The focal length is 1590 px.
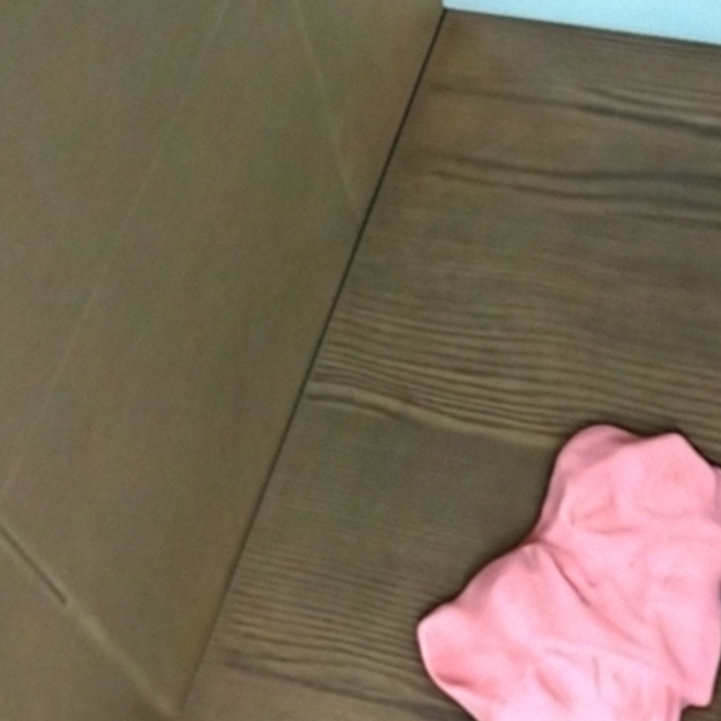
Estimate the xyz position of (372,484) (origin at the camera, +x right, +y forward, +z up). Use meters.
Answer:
(0.008, 1.034, -0.081)

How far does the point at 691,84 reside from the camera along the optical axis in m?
1.16

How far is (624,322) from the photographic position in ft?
3.49

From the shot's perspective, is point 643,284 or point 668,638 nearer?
point 668,638

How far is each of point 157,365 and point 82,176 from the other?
14.4cm

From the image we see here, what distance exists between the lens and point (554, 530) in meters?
0.96

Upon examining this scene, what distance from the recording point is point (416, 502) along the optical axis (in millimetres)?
1022

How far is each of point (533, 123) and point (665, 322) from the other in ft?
0.64

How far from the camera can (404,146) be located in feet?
3.84

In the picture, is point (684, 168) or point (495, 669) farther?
point (684, 168)

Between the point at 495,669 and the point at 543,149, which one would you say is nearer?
the point at 495,669

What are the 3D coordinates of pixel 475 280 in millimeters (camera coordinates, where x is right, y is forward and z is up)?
(80, 1101, 55)

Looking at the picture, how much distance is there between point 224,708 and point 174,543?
0.405ft

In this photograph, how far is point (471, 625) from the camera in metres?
0.94

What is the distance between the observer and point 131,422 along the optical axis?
83.8 centimetres

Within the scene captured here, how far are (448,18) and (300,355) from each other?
322 millimetres

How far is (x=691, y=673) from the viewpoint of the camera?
0.92 metres
